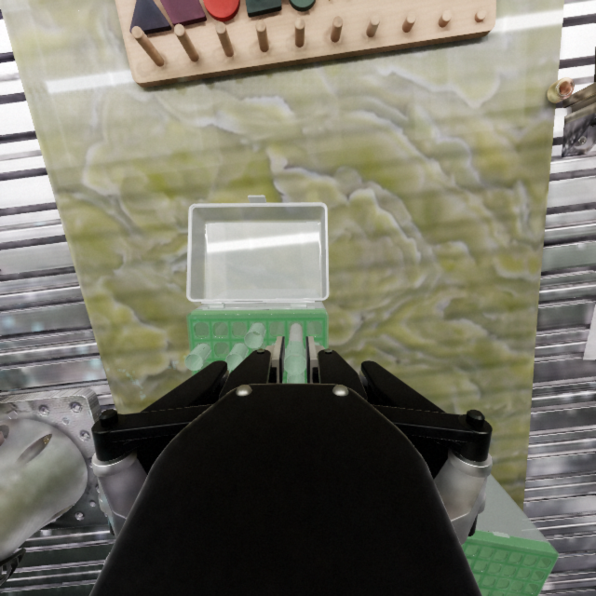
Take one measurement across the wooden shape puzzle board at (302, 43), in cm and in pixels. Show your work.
Actual span ≈ 34.4 cm
Edges: (124, 43), (439, 43)
Span in pixels = 439 - 124 = 315 px
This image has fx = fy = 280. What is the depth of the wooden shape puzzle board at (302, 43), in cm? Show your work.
Distance from the camera = focal length · actual span / span in pixels = 280 · 34.4 / 315 = 30.6 cm
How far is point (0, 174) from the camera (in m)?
0.352
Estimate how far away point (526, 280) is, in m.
0.370
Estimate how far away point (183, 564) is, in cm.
4.4
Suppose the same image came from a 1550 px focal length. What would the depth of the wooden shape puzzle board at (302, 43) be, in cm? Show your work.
Distance from the camera = focal length · actual span / span in pixels = 1550 · 34.4 / 315 = 169.3 cm
